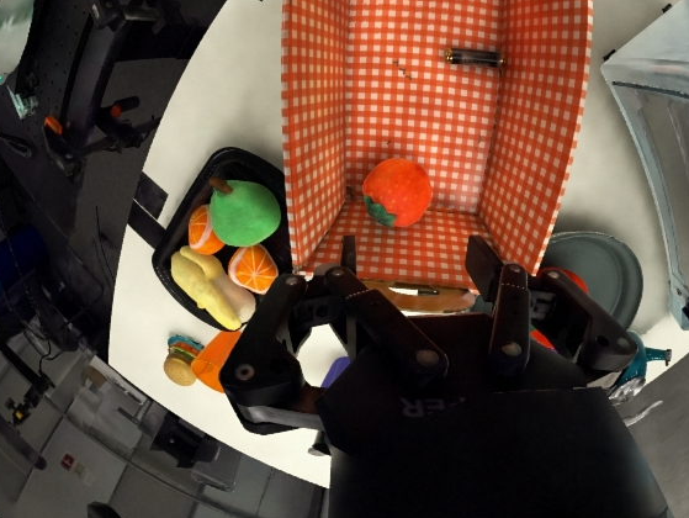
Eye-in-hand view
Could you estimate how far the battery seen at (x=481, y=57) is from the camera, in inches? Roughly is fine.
7 in

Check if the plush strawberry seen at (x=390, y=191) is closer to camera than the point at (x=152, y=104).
Yes

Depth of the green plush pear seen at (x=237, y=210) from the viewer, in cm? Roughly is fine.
23 cm

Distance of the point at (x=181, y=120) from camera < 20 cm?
No

